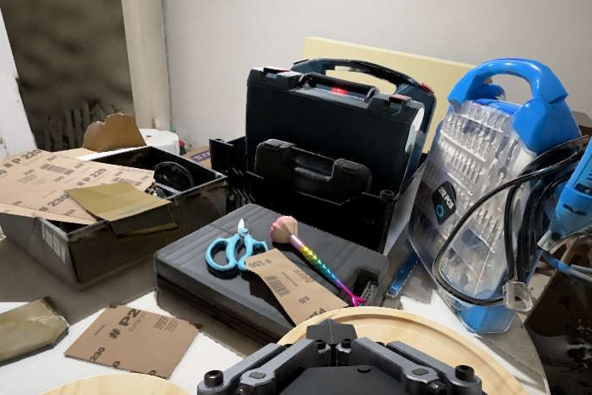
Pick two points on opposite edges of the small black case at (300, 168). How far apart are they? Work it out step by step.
True size ≈ 21.9 cm
Opposite edges: (256, 155), (369, 190)
Apparent size = √((369 - 256)² + (190 - 155)²) = 118 px
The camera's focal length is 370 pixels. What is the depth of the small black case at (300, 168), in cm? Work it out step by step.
Distance = focal length × true size / apparent size = 370 × 21.9 / 118 = 68.7 cm
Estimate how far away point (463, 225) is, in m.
0.435
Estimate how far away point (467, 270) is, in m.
0.542
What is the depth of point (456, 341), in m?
0.308
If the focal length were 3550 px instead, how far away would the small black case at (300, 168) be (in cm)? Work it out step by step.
Distance = focal length × true size / apparent size = 3550 × 21.9 / 118 = 658.9 cm
